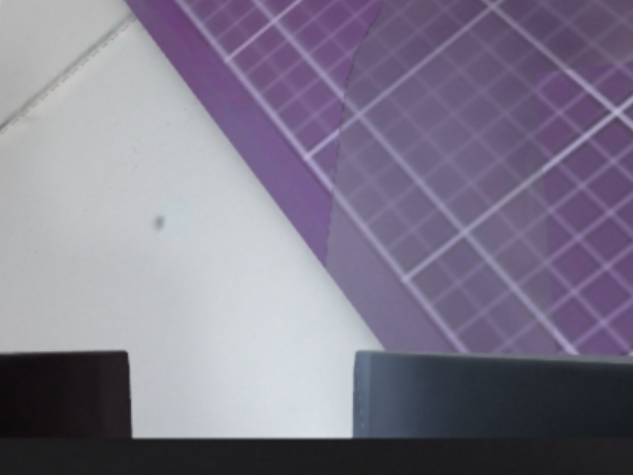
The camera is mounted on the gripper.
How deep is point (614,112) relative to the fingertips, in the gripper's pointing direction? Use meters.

0.120 metres

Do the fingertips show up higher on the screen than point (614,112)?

no

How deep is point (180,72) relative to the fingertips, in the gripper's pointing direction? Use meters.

0.186 metres

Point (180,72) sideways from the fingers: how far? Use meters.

left 0.028 metres

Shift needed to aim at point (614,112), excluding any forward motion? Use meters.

right 0.093 metres, then up 0.025 metres

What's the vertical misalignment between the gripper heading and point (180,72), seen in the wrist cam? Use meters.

up 0.033 metres

